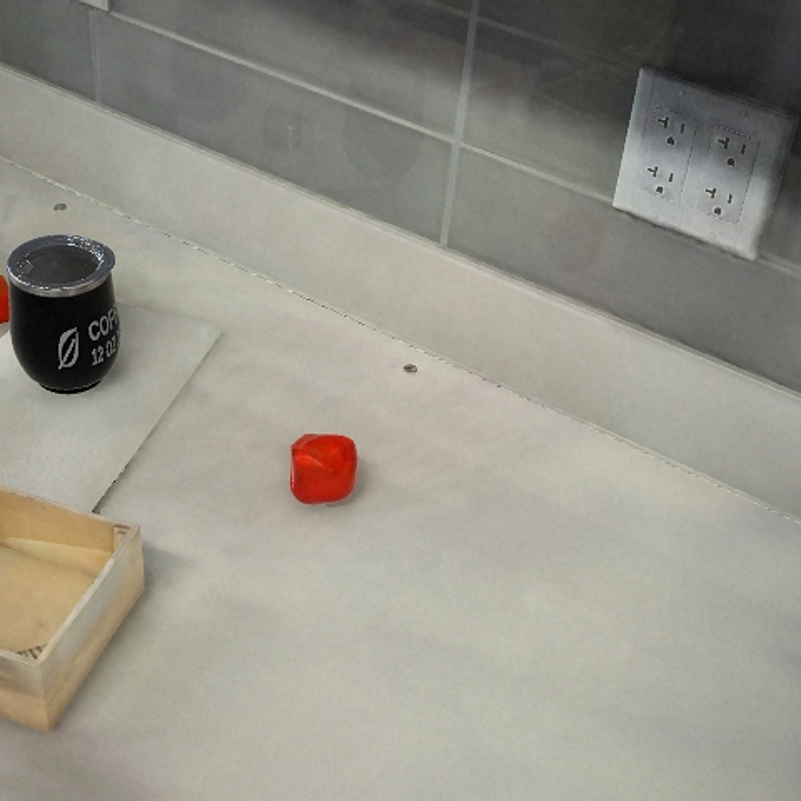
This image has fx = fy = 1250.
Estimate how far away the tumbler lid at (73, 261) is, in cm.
97.9
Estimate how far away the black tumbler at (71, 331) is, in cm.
99.8
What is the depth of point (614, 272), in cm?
100.9
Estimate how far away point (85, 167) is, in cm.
129.5
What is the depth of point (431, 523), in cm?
97.7
